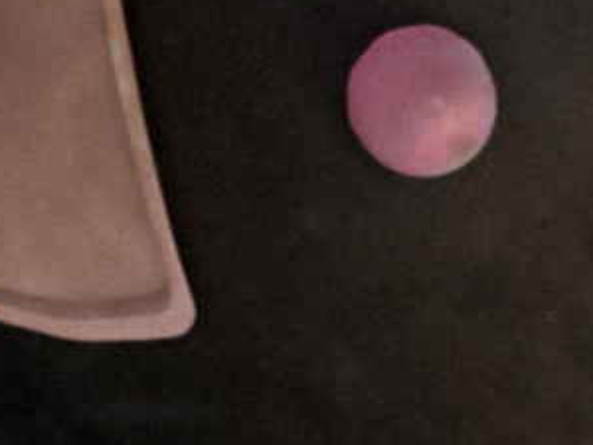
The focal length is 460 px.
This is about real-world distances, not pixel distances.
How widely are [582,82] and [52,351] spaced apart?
27.8 centimetres

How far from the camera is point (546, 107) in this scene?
13.0cm

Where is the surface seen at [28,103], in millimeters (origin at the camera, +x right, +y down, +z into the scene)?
(-112, -46, 166)

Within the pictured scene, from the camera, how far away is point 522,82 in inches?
5.07

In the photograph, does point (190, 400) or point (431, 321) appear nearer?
point (431, 321)

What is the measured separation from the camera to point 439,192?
0.150m

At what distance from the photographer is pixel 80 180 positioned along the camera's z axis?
6.90 inches

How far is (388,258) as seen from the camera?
16.3 cm

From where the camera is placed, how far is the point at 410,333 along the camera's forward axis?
175mm

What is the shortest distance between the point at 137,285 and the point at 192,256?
0.032 metres

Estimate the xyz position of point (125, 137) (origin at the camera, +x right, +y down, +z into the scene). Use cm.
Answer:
(-6.4, -3.0, 16.3)

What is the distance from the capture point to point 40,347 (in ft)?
0.763

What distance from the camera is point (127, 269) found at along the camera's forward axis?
0.188 m

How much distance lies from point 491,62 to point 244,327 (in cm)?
13.8

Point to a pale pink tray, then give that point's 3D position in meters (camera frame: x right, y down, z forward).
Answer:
(16, 56), at (-0.117, -0.065, 0.159)

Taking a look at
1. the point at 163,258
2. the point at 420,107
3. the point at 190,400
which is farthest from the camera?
the point at 190,400

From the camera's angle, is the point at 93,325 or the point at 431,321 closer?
the point at 431,321

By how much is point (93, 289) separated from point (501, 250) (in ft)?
0.563
